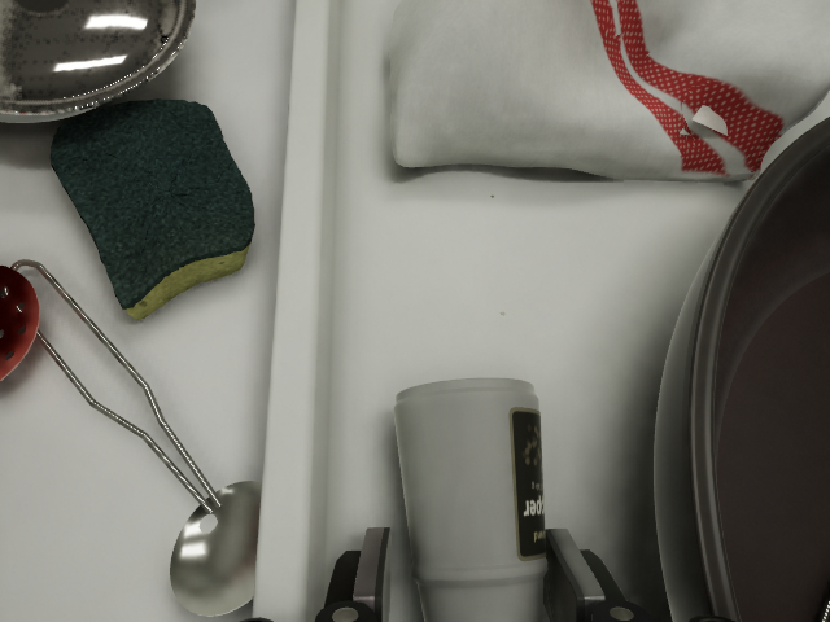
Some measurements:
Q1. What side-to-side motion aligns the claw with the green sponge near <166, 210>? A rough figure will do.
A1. Left: 10 cm

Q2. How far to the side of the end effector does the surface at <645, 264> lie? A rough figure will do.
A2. Right: 7 cm

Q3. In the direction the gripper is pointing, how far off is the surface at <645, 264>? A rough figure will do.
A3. 7 cm

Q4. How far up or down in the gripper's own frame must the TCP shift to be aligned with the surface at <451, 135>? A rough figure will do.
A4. Up: 13 cm

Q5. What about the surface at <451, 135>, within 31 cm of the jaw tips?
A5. Yes

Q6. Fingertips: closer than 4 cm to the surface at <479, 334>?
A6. No

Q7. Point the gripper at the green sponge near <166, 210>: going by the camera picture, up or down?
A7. Up

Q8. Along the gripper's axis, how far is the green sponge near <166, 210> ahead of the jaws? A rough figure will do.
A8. 3 cm

